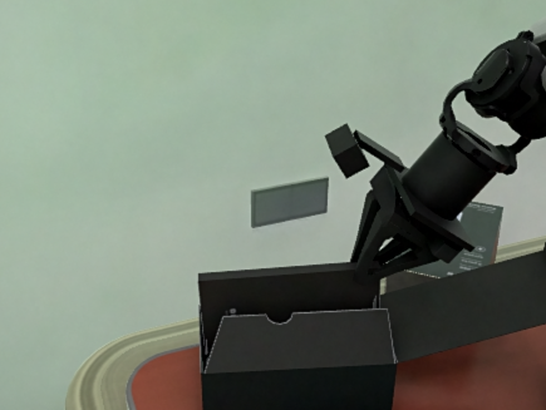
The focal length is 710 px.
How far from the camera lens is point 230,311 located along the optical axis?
2.198 ft

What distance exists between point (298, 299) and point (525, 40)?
296mm

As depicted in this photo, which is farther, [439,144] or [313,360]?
[313,360]

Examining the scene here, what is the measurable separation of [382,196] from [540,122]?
0.469 ft

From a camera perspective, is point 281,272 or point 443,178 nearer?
point 443,178

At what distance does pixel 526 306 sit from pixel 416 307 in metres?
0.098

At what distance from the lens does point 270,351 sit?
64.8 cm

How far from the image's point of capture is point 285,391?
2.158 feet

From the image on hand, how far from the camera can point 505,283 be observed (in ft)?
2.296

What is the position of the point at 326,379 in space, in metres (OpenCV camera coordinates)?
(0.047, 0.154, 0.655)

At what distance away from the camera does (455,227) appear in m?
0.613

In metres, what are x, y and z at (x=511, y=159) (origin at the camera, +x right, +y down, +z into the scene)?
(0.199, -0.039, 0.613)

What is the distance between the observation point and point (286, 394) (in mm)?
659

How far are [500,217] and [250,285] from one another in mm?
356

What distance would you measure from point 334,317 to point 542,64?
280 millimetres

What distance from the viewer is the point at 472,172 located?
0.593 m

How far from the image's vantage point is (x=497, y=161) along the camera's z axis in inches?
23.15

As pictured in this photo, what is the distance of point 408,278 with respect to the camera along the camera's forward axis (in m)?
0.767

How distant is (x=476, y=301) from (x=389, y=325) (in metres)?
0.090

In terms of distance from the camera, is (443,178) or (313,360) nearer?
(443,178)

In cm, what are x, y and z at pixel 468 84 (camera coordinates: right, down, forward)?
(15.9, -9.9, 58.9)
